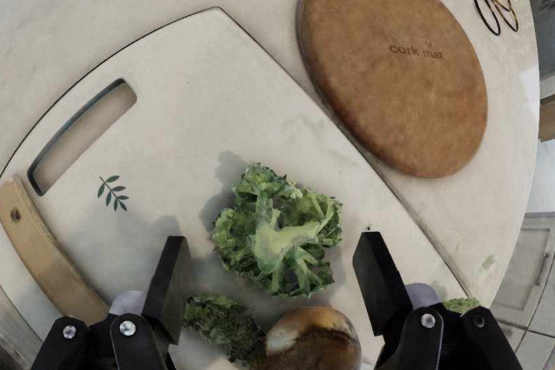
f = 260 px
> alignment move for the brown round trivet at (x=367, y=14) (millimetres)?
right by 69 millimeters / up by 97 millimeters
> To get my fingers lined up with the point at (x=360, y=215), which way and how far do I move sideways (millimetres)?
right by 47 millimeters
> What translation, sideways and vertical only, points the jaws at the point at (x=268, y=21) (millimetres)?
left by 1 millimeter / up by 87 millimeters
> As the gripper's camera sees it, which way, up or down, to aim at the point at (x=0, y=88)?
up
> To center the gripper on the point at (x=0, y=88), go left or right?
left
> how far ahead of the gripper tips is the brown round trivet along its axis
Measure in millimetres.
104 millimeters
